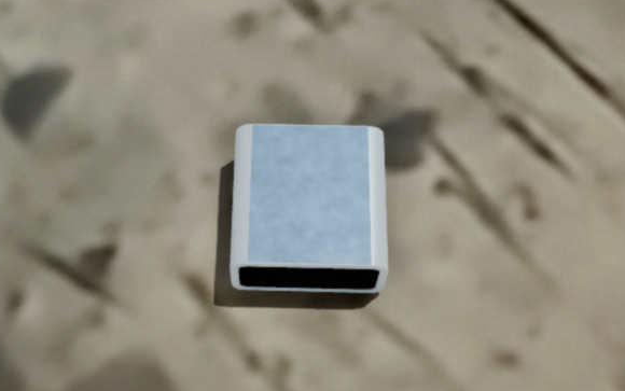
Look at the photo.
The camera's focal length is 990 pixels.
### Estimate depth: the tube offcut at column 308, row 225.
Around 0.187m.

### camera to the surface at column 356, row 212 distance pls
Looks like 0.188m.

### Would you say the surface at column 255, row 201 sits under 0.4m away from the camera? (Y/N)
Y.

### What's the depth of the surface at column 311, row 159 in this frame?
Approximately 0.192m.

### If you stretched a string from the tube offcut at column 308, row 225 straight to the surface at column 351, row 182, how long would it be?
0.012m

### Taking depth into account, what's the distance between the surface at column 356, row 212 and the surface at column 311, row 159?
approx 0.014m

